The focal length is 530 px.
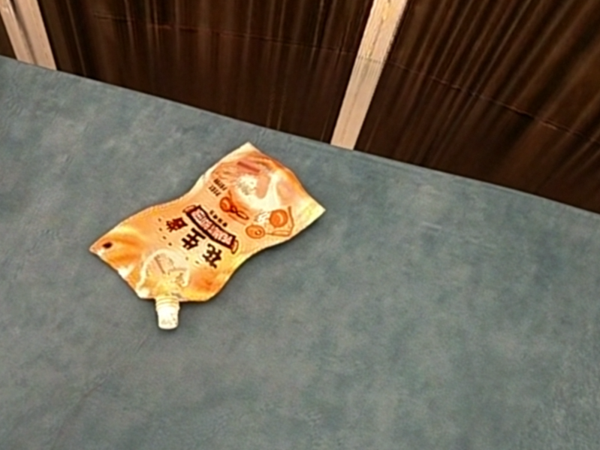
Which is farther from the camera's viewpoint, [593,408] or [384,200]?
[384,200]

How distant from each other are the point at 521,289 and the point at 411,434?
0.192m

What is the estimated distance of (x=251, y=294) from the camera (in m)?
0.475

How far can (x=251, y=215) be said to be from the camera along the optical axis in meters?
0.487

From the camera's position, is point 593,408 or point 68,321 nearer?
point 68,321

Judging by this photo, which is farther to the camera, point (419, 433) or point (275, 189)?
point (275, 189)

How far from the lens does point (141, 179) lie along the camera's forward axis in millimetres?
523

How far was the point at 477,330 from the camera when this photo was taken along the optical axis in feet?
1.617

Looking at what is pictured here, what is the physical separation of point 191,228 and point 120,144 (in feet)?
0.432

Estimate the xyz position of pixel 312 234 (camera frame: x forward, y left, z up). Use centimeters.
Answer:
(52.1, -1.2, -0.9)

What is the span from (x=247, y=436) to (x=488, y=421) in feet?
0.674

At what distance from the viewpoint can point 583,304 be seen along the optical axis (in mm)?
528

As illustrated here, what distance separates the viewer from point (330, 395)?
43.6 centimetres

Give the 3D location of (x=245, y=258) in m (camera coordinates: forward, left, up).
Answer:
(0.484, 0.050, -0.031)

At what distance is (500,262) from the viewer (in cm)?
53.9

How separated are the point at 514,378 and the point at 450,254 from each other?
0.131 metres

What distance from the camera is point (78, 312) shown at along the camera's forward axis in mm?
440

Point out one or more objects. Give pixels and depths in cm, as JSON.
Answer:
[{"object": "orange spout pouch", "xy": [224, 226], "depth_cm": 48.1}]
